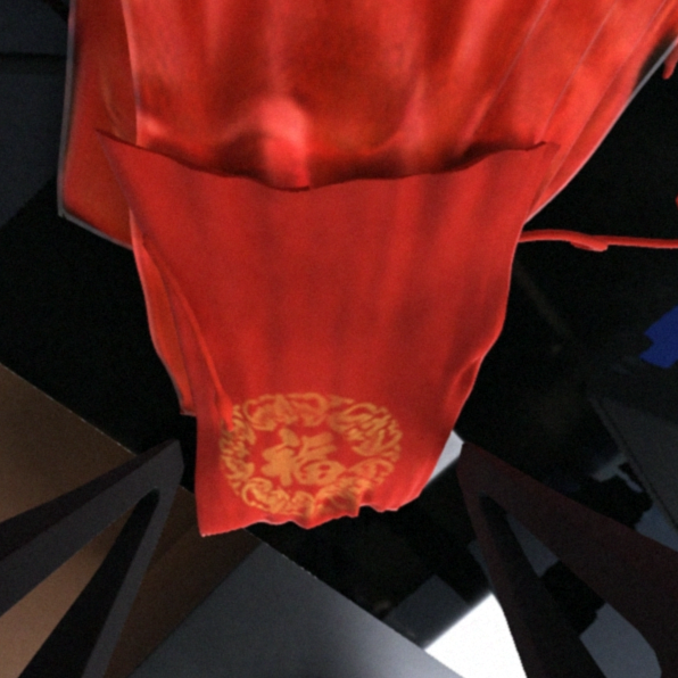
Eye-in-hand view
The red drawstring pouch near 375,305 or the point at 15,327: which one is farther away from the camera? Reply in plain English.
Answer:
Measured from the camera, the farther of the red drawstring pouch near 375,305 and the point at 15,327 is the point at 15,327.
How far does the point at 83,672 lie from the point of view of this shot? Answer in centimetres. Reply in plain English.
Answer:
The distance from the camera to the point at 83,672 is 6.5 centimetres.
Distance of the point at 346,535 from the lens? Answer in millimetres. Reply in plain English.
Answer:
The estimated depth of the point at 346,535 from the camera is 136 millimetres.
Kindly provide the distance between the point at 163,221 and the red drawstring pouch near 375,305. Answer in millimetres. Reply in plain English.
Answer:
The real-world distance between the point at 163,221 and the red drawstring pouch near 375,305 is approximately 48 millimetres.
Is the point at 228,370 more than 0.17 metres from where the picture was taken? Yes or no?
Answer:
no
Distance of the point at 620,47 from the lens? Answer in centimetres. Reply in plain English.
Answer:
From where the picture was taken, the point at 620,47 is about 5.5 centimetres away.
